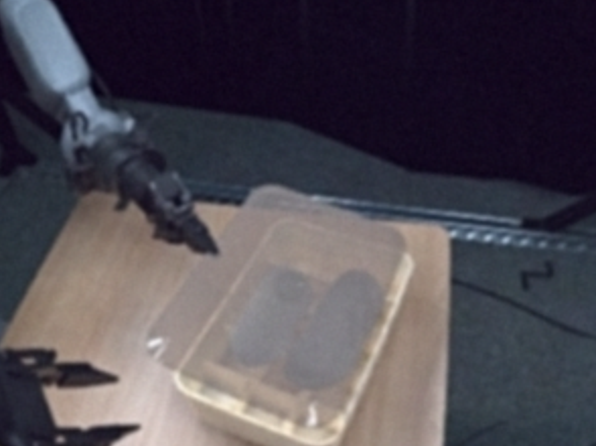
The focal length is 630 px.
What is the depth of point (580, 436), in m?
1.211
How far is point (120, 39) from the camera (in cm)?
218.4
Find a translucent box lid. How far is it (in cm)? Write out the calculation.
Pixel: (246, 321)
Opposite edges: (199, 263), (370, 336)
Apparent size = √((370 - 199)² + (336 - 263)²) = 186 px
Physical size ≈ 19.6 cm
Depth = focal length × physical size / apparent size = 630 × 19.6 / 186 = 66.4 cm
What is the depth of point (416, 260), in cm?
86.5
